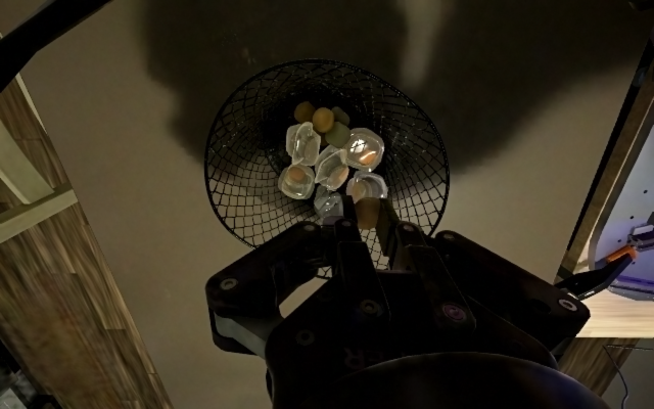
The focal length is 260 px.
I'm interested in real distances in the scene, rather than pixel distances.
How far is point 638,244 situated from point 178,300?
680 mm

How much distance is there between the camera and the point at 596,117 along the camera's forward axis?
0.927 ft

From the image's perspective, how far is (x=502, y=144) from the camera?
0.29 metres

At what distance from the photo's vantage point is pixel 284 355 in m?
0.07

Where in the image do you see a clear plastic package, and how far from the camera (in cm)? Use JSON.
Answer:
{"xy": [306, 137], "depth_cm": 26.0}

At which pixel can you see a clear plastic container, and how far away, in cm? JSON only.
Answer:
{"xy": [363, 153], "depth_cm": 26.5}

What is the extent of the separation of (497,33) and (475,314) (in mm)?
288

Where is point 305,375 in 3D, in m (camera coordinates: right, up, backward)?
(-0.005, -0.042, -0.064)

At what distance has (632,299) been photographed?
0.43 meters

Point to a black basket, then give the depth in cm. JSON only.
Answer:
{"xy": [304, 94], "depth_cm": 27.2}

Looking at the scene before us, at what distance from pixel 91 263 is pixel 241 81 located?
1.81 m

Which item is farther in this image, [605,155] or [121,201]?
[605,155]

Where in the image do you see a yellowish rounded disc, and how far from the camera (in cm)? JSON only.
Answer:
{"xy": [325, 120], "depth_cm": 26.7}

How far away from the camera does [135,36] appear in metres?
0.26

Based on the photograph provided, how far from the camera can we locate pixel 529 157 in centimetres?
30.1

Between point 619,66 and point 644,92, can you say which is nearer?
point 619,66

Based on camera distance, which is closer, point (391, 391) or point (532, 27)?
point (391, 391)

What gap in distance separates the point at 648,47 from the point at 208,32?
1.753 ft

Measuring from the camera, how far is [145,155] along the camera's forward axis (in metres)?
0.30

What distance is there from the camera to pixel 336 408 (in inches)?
1.69

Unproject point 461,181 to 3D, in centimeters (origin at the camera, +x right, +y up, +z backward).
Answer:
(16.3, 2.8, -31.3)
